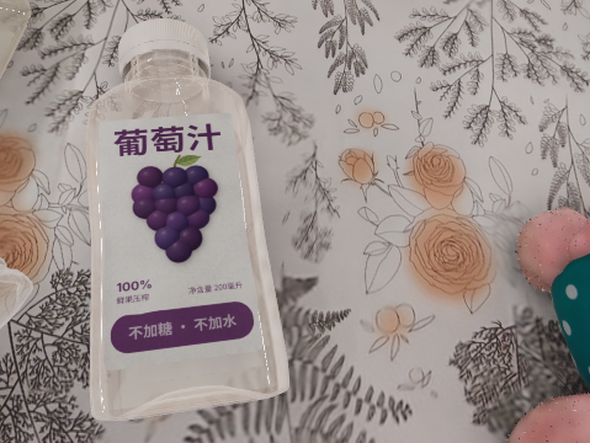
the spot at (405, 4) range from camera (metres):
0.292
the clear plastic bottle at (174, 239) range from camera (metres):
0.187
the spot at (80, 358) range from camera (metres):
0.206
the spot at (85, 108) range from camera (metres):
0.244
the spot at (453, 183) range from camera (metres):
0.256
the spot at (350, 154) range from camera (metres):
0.254
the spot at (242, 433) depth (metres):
0.205
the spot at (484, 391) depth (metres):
0.224
